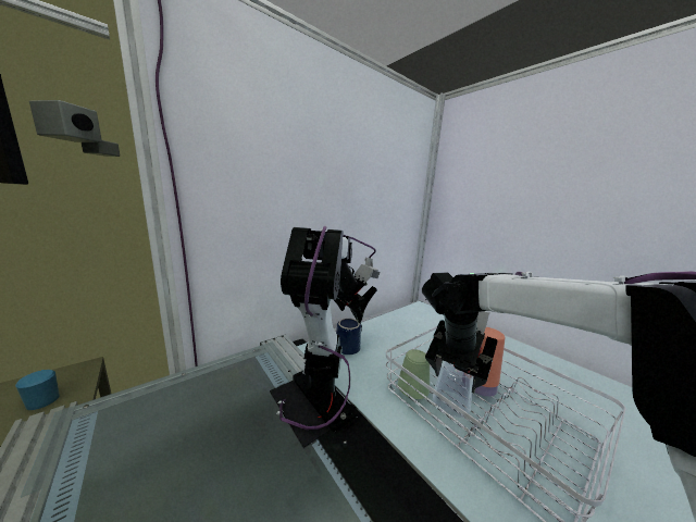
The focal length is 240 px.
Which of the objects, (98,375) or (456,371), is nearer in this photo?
(456,371)

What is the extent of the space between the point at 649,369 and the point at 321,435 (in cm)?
51.8

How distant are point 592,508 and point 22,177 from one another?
1.153 metres

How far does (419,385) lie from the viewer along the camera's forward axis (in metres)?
0.599

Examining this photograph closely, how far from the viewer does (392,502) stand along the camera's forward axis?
407 millimetres

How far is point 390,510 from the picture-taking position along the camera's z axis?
39.7 cm

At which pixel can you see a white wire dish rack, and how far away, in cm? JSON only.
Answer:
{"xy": [544, 471], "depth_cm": 36.4}

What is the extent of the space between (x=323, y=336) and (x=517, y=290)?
1.158 feet

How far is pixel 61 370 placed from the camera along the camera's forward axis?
0.799 metres

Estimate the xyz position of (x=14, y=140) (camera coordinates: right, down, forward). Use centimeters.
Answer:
(-66.1, -23.8, 48.3)

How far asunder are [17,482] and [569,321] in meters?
0.883

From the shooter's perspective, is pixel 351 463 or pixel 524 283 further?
pixel 351 463

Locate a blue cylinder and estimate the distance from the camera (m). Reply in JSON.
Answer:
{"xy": [39, 387], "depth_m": 0.650}

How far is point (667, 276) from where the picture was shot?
216mm

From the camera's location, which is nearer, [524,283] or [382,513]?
[524,283]

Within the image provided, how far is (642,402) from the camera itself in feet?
0.669

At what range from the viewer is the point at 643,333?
0.663ft

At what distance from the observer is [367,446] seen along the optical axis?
501 mm

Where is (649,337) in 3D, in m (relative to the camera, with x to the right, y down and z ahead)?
(0.246, 0.062, 0.199)
